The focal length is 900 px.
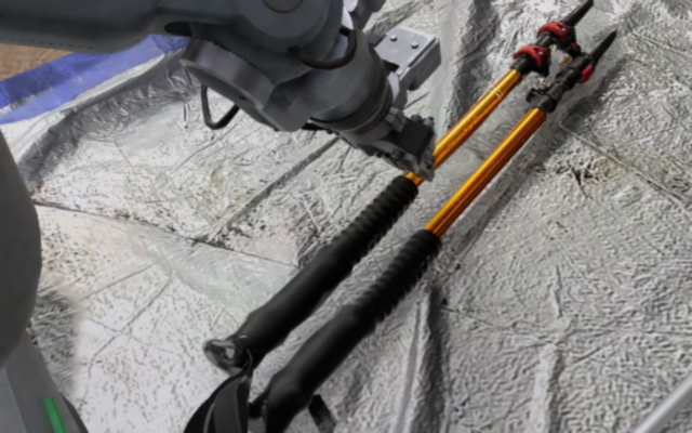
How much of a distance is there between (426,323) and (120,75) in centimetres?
50.7

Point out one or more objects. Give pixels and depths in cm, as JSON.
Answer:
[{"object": "orange hiking pole", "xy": [373, 225], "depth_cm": 74.7}]

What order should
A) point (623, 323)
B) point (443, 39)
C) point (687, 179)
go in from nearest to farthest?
point (623, 323), point (687, 179), point (443, 39)

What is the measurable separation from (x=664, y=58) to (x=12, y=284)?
893 millimetres

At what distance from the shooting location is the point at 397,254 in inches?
30.73

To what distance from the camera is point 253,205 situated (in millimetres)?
844

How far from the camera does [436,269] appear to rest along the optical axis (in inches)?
30.10

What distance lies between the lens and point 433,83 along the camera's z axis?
37.73 inches

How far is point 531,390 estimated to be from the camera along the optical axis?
668 millimetres

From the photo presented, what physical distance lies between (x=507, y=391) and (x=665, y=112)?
1.236ft

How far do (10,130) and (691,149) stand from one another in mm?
699

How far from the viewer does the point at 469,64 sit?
3.210 feet

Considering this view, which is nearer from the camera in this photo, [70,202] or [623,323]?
[623,323]

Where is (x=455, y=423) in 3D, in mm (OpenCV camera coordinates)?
(80, 151, 653)

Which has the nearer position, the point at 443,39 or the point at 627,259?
the point at 627,259

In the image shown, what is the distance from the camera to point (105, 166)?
0.907m

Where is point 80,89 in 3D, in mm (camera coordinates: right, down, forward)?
(-300, -143, 1011)

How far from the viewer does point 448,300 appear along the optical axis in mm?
738
